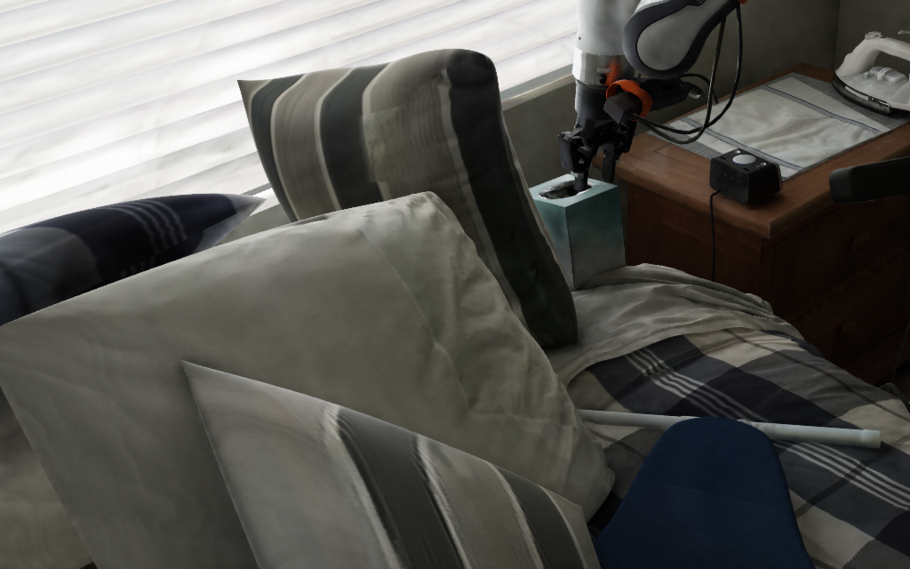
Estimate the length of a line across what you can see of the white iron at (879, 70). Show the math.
Actual span ~ 14.4 cm
Endpoints: (865, 109), (892, 38)
Span in pixels = sqrt((892 - 865)**2 + (109 - 38)**2) = 76 px
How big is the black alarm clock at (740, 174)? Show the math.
Actual span ~ 12.6 cm
Endpoints: (711, 160), (777, 192)
Span in pixels = sqrt((777 - 711)**2 + (192 - 160)**2) = 73 px
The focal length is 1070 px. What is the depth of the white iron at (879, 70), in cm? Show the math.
Depth = focal length * actual span / span in pixels = 1070 * 14.4 / 76 = 202.7 cm
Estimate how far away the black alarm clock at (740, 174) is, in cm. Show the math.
Depth = focal length * actual span / span in pixels = 1070 * 12.6 / 73 = 184.7 cm
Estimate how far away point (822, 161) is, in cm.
198.1
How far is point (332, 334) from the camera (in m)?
1.01
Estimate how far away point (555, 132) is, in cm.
210.9
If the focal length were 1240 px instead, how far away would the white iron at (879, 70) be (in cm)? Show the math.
Depth = focal length * actual span / span in pixels = 1240 * 14.4 / 76 = 234.9 cm
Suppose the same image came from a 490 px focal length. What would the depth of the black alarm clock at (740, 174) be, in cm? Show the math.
Depth = focal length * actual span / span in pixels = 490 * 12.6 / 73 = 84.6 cm
